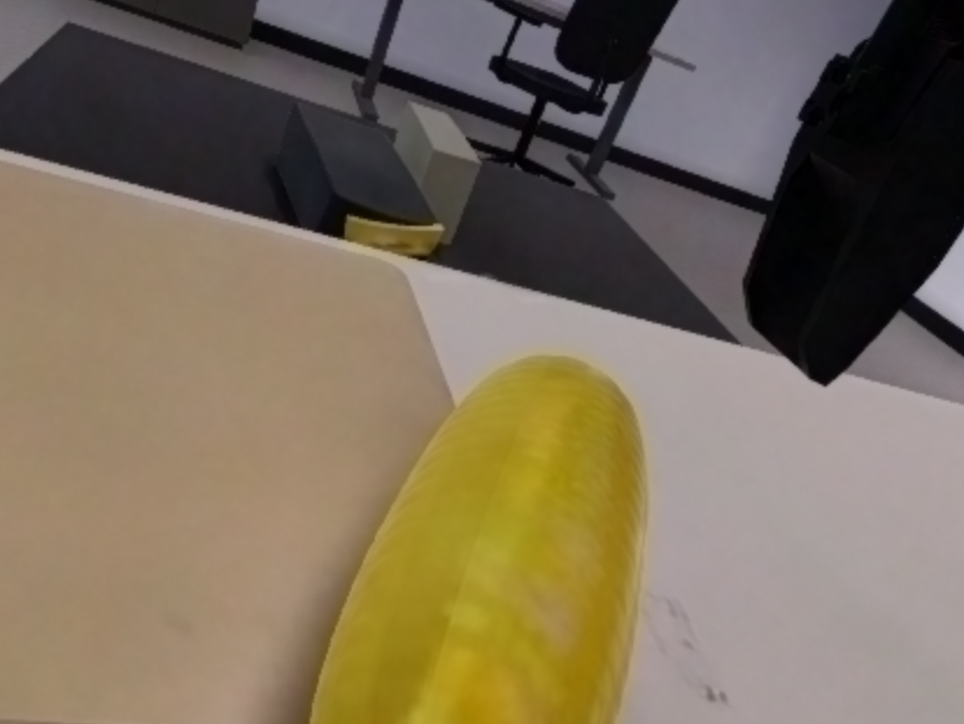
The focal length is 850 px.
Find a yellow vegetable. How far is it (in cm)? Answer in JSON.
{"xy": [494, 613], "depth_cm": 7.5}
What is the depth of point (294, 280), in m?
0.194
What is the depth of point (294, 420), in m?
0.146
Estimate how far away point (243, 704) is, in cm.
9.5
